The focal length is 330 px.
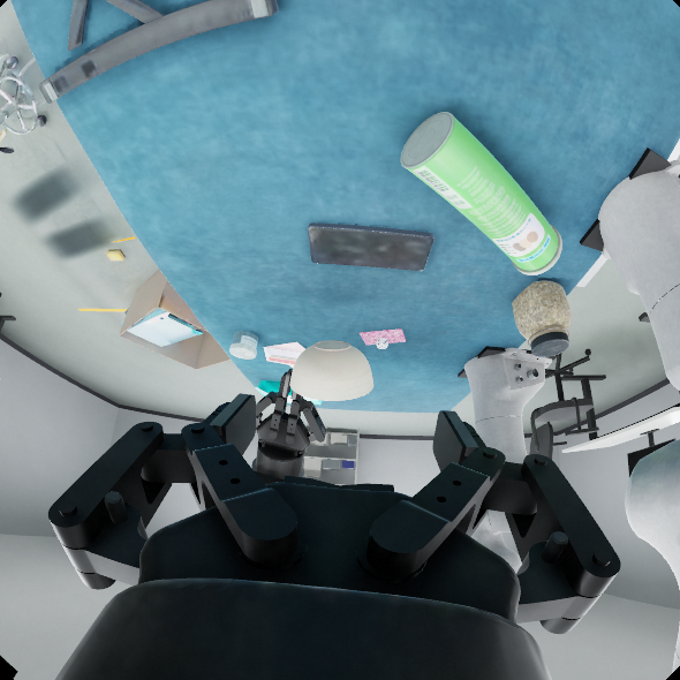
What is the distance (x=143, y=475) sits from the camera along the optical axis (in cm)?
9.5

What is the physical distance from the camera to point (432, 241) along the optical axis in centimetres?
38.3

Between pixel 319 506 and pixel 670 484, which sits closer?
pixel 319 506

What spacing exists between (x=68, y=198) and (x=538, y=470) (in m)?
1.890

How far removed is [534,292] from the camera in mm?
430

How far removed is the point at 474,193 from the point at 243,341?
0.529 meters

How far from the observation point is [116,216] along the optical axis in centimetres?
125.3

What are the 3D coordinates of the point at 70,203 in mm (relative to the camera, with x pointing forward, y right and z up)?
(1138, -1350, 680)

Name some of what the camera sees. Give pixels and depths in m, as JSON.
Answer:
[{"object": "green chips can", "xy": [493, 190], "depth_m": 0.243}, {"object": "jar", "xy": [529, 306], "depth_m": 0.437}, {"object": "black smartphone", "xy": [324, 243], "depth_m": 0.404}]

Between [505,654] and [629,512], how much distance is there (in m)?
0.363

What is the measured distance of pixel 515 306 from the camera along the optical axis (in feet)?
1.556

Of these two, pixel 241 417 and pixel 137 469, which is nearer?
pixel 137 469

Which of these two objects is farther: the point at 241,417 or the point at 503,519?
the point at 503,519

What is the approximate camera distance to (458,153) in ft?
0.716

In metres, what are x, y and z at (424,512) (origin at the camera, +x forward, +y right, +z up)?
(0.062, 0.018, -0.037)

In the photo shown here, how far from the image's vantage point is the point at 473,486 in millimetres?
74

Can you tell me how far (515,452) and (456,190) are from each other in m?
0.544

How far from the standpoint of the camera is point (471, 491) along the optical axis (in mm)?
72
